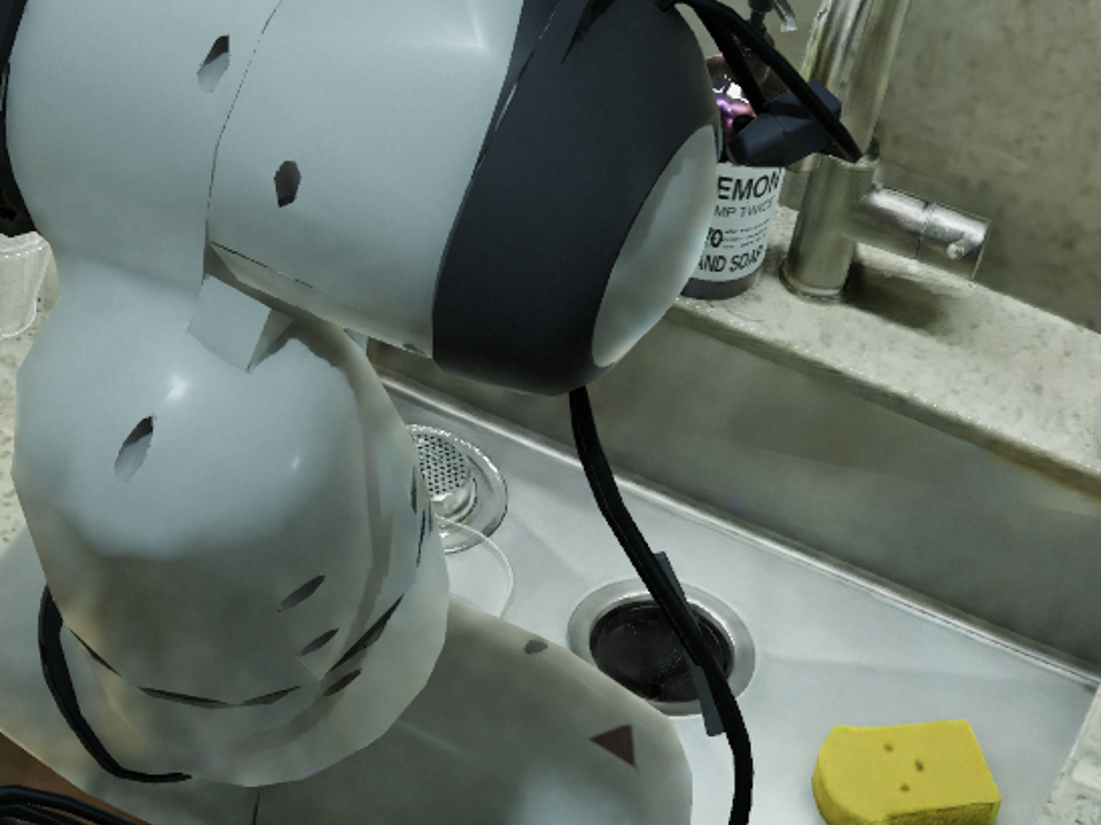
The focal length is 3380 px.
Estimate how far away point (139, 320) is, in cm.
87.9
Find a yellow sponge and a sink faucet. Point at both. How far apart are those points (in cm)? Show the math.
Yellow sponge: pixel (928, 791), depth ≈ 197.0 cm
Sink faucet: pixel (832, 206), depth ≈ 202.6 cm
Difference in the image plane ≈ 34.9 cm
Depth difference = 202.6 - 197.0 = 5.6 cm
Total distance = sqrt(difference in the image plane^2 + depth difference^2) = sqrt(34.9^2 + 5.6^2) = 35.3 cm
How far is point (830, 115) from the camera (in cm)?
90.3
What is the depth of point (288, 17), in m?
0.83
